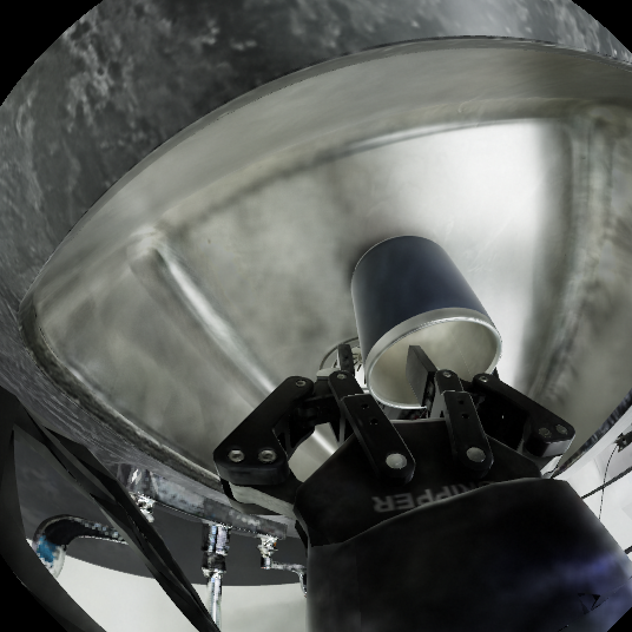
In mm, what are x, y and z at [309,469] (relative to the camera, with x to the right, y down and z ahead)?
(-13, 224, 365)

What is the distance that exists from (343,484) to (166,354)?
0.182 m

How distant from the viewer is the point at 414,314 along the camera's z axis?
137 millimetres

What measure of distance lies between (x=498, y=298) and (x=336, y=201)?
18.7 centimetres

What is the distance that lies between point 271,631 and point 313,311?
1.775ft

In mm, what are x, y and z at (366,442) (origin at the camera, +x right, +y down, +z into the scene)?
(15, 38, 77)

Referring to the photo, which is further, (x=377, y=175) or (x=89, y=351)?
(x=377, y=175)

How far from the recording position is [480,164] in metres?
0.160

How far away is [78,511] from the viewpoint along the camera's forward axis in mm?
140

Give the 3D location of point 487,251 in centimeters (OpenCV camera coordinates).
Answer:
(14.8, -5.8, 20.7)

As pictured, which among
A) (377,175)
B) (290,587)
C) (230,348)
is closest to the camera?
(377,175)

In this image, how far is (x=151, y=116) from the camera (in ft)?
0.125

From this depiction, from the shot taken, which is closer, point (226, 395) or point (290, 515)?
point (290, 515)

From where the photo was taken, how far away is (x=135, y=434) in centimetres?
14.2

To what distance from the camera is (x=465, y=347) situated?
0.620 feet

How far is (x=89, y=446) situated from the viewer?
0.156 metres

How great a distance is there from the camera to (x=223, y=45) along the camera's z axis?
0.031 metres

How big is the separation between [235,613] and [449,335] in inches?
18.74

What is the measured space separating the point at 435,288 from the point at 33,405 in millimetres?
289

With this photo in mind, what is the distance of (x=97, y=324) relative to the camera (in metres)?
0.141

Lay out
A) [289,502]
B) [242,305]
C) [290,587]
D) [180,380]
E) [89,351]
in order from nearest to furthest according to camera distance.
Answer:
[289,502], [89,351], [180,380], [242,305], [290,587]

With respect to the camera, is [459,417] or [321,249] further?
[321,249]

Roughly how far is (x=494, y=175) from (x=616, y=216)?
13.6cm
